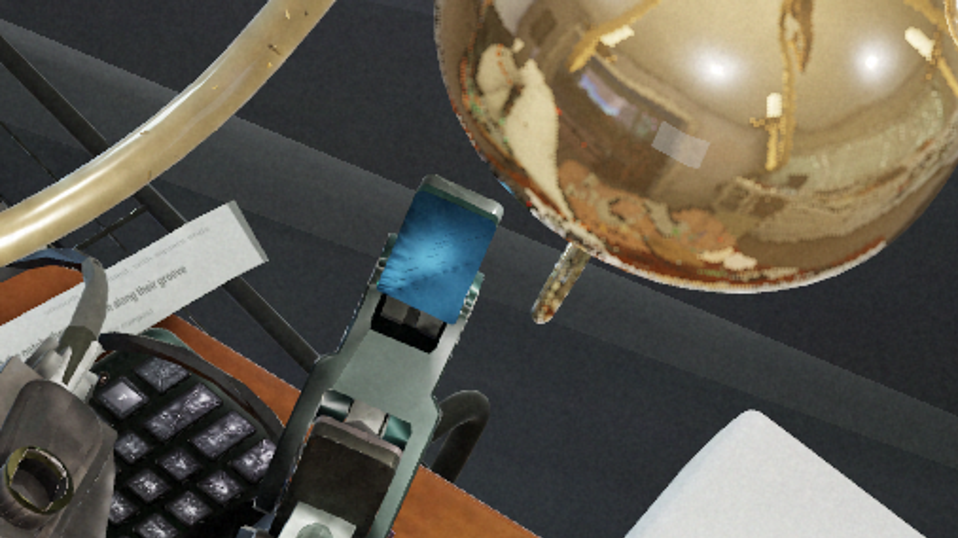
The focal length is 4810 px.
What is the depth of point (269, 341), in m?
3.081
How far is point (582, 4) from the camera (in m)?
0.959
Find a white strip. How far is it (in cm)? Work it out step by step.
Pixel: (192, 271)
Endpoints: (154, 242), (188, 302)
Apparent span = √((188 − 154)² + (302 − 242)²) = 69 px
Actual span ≈ 3.0 cm
Depth = focal length × actual span / apparent span = 4810 × 3.0 / 69 = 209.1 cm
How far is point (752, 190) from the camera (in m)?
0.965
